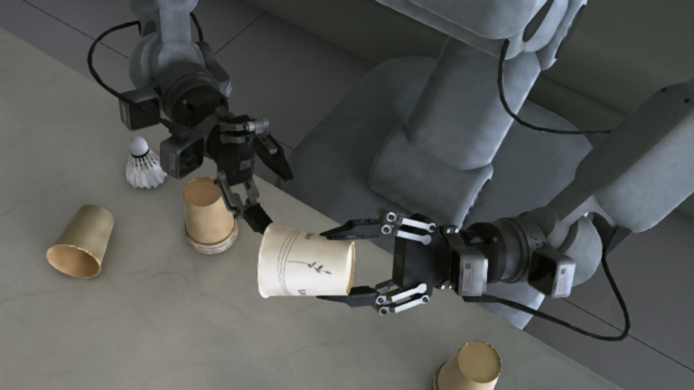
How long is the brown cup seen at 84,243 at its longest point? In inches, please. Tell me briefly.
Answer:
Roughly 4.0 inches at its longest.
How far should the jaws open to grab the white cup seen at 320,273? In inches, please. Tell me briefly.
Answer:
Close to 2.4 inches.
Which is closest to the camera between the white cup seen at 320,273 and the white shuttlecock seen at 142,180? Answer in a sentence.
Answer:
The white cup is nearer.
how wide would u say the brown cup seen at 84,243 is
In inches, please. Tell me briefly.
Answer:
Maybe 2.4 inches.
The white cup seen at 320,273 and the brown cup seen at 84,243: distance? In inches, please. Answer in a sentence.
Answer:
That's roughly 15.9 inches.
